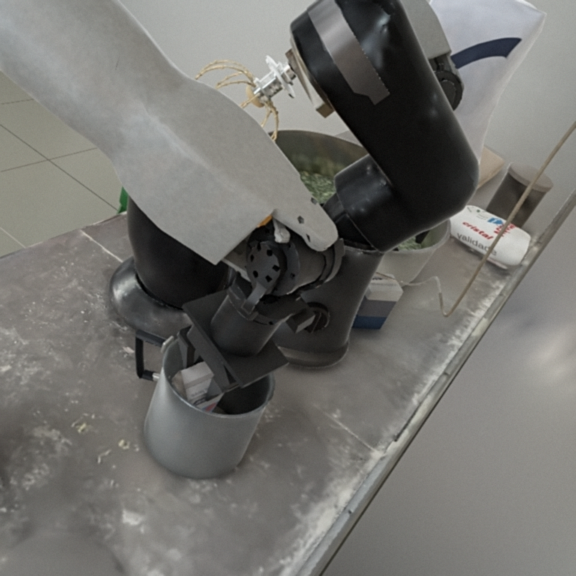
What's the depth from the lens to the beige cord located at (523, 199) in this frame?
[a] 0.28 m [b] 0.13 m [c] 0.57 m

[c]

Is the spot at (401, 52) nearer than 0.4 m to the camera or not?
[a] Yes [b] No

[b]

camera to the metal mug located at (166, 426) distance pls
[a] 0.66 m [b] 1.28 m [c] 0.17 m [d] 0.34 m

[a]

